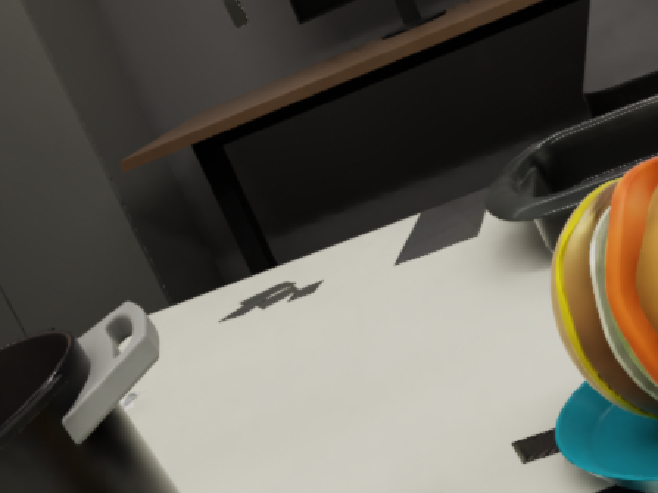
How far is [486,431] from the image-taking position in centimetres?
37.0

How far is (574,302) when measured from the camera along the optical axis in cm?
29.5

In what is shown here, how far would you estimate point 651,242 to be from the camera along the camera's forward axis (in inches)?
10.59

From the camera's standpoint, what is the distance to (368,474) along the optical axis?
378 mm

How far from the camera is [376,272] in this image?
0.629 m

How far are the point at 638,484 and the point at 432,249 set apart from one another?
0.346 metres

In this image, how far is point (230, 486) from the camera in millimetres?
422

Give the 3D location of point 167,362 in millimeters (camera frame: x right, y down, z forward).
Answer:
(-88, 63, 637)

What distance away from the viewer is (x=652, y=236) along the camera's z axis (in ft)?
0.883

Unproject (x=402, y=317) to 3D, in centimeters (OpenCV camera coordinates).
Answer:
(3.4, 3.2, 53.0)

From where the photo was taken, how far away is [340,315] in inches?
22.74

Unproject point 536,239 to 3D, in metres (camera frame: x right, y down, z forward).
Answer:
(0.101, -0.004, 0.558)

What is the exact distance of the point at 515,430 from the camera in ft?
1.186
